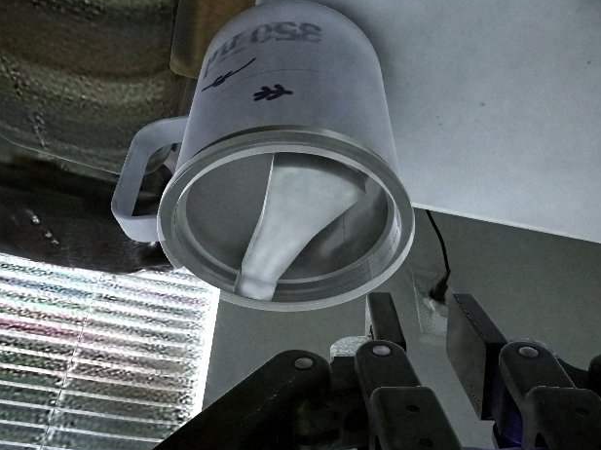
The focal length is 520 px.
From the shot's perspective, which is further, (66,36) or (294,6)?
(66,36)

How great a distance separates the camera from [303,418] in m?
0.113

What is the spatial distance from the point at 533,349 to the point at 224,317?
58.6 centimetres

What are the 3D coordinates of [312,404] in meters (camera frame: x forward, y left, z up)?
(0.113, -0.003, -0.039)

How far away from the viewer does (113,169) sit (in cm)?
36.6

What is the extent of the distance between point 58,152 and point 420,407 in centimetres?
33.2

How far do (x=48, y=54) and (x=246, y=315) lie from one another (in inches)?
17.66

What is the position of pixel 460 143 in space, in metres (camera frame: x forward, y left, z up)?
(0.285, -0.088, 0.045)

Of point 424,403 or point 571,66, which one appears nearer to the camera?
point 424,403

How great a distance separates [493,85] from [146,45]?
0.640 feet

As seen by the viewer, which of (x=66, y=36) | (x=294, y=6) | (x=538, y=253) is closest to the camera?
(x=294, y=6)

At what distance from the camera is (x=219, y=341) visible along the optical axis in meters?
0.654

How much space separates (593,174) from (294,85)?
8.37 inches

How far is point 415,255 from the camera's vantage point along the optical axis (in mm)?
843

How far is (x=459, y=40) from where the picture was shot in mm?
241

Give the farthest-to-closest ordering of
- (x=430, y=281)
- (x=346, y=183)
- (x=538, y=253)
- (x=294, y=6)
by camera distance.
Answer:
(x=538, y=253) → (x=430, y=281) → (x=294, y=6) → (x=346, y=183)

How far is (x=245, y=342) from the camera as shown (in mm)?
662

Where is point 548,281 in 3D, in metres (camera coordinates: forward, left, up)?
(0.885, -0.428, -0.096)

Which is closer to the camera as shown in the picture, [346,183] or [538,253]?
[346,183]

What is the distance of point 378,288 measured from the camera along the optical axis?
0.777 meters

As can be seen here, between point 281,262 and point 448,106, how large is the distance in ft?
0.430

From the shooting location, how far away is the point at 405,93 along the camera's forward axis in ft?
0.863

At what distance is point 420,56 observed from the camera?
0.248 metres
